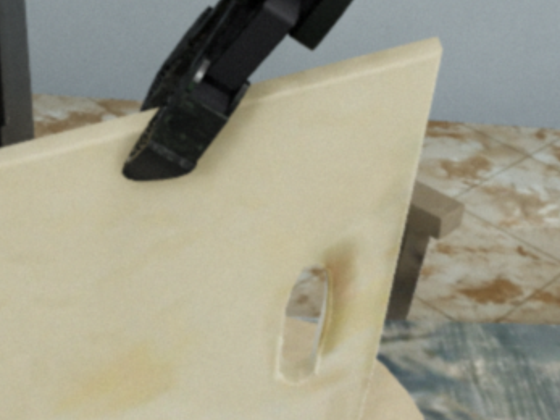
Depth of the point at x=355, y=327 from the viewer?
In camera coordinates, the point at x=355, y=327 has a depth of 645 millimetres.
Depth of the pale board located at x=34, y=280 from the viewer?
In camera coordinates, the pale board located at x=34, y=280 has a depth of 616 millimetres.
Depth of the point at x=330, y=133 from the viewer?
In camera coordinates, the point at x=330, y=133 has a depth of 567 millimetres.
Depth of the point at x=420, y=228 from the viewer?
In camera coordinates, the point at x=420, y=228 has a depth of 1680 millimetres.
